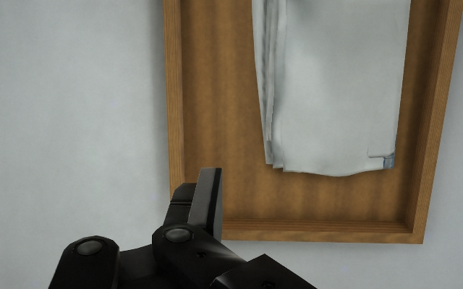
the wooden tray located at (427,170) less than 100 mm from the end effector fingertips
No
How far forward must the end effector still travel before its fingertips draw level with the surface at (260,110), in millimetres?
Around 155 mm
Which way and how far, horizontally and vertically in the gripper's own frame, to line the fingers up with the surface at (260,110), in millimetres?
Left: 23 mm / down: 23 mm
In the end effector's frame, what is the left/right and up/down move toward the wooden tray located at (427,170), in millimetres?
Right: 83 mm / down: 57 mm
